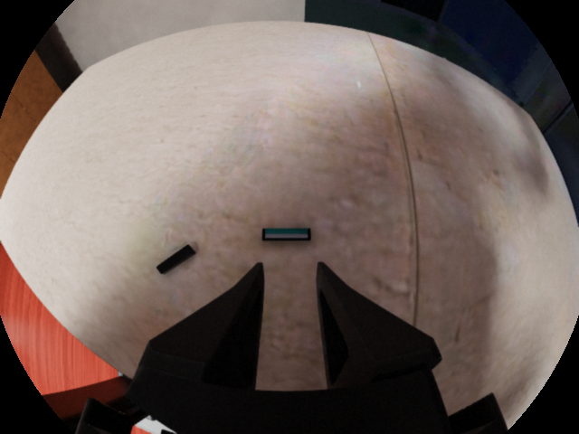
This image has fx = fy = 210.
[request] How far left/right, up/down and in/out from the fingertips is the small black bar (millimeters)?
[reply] left: 108 / down: 34 / forward: 36
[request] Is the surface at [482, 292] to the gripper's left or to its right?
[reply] right
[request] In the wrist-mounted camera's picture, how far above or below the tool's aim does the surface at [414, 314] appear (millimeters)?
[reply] down: 66
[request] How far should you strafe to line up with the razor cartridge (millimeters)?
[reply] left: 2
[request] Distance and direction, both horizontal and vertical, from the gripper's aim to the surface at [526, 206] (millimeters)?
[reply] right: 406 / up: 6
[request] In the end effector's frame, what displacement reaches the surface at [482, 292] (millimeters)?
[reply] right: 210 / down: 64 / forward: 8
